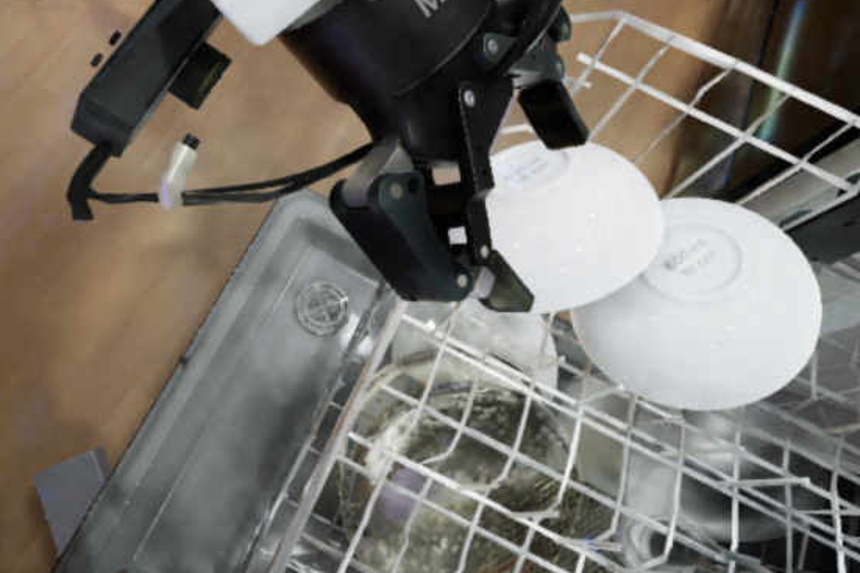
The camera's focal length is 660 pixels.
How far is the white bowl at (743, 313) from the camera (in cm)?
45.3
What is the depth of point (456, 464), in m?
0.64
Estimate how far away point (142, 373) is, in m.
1.03
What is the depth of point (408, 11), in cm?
20.0
